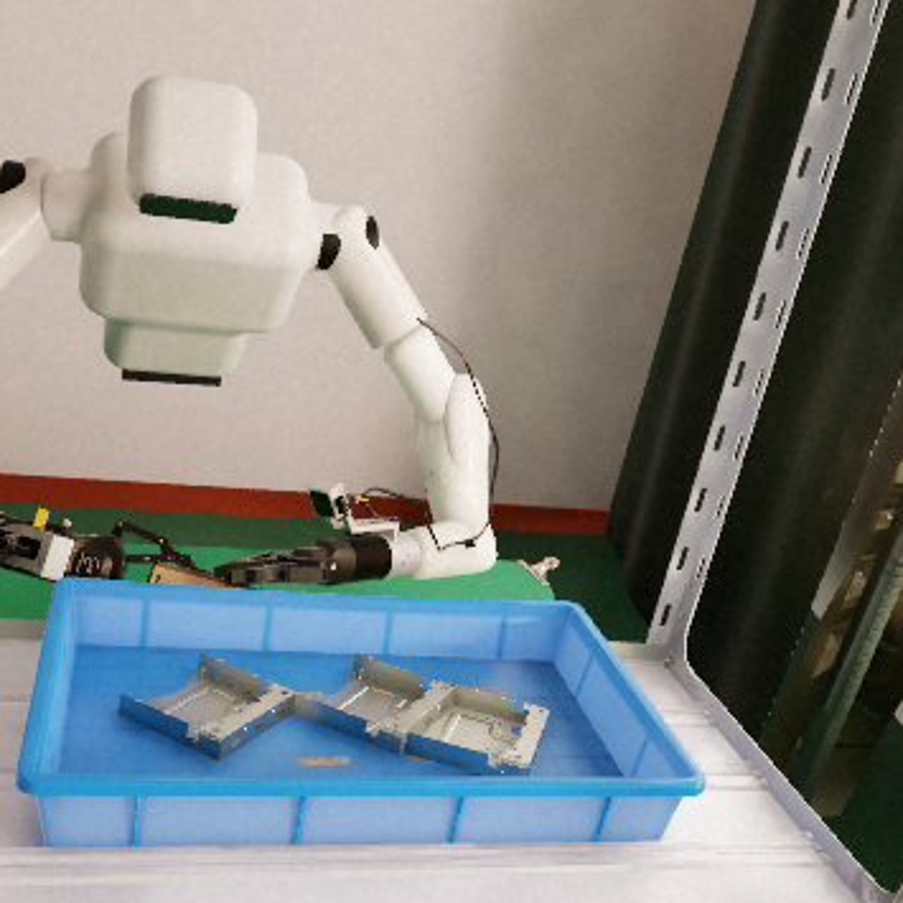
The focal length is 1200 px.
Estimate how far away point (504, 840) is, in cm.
101.0
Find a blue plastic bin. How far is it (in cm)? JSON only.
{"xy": [75, 782], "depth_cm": 87.8}
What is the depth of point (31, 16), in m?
2.71
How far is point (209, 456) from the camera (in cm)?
330.2
